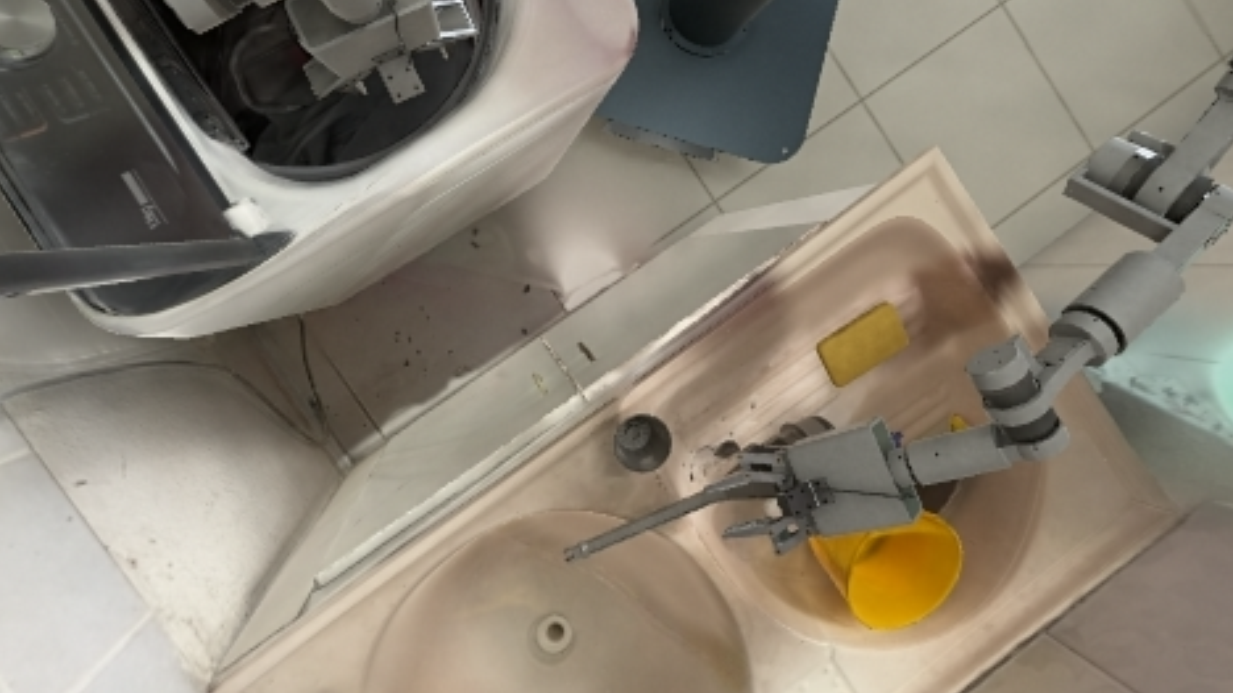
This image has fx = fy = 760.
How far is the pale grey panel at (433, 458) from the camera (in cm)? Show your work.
Actual size ≈ 38.3 cm
Edges: (342, 523), (562, 368)
Size in pixels = sqrt((562 - 342)^2 + (523 - 368)^2) = 269 px
Depth = focal length * actual size / size in pixels = 760 * 38.3 / 269 = 108.2 cm
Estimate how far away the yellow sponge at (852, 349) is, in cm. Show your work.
Actual size ≈ 11.7 cm
Edges: (824, 368), (900, 320)
Size in pixels = sqrt((900 - 824)^2 + (368 - 320)^2) = 90 px
Depth = focal length * actual size / size in pixels = 760 * 11.7 / 90 = 98.8 cm
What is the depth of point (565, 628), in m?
1.09
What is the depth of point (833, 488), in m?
0.74
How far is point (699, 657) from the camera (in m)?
1.00
